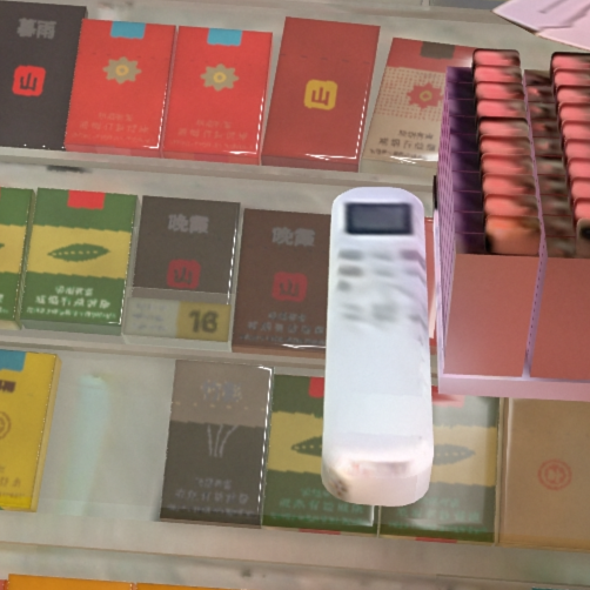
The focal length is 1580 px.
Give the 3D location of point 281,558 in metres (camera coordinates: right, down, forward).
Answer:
(-0.007, 0.137, 0.829)

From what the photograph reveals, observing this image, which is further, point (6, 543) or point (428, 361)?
point (6, 543)

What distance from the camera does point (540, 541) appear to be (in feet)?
2.694

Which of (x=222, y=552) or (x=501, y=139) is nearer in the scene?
(x=501, y=139)

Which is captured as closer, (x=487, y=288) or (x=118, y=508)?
(x=487, y=288)

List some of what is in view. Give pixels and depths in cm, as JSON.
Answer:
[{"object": "white handheld electronics", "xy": [361, 339], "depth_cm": 49.7}]

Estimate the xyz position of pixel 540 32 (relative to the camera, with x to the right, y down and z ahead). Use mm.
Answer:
(106, -114, 683)

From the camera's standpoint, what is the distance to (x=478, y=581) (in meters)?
0.836

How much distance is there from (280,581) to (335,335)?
1.196 feet

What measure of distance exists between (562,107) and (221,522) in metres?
0.378

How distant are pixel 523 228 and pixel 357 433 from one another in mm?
77

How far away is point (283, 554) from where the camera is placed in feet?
2.721

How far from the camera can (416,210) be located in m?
0.553

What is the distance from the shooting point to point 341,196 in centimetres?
55.9

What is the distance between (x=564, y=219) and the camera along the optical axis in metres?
0.483

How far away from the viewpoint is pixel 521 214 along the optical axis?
1.551 feet

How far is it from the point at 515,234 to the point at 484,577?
400 millimetres

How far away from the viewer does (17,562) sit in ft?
2.756
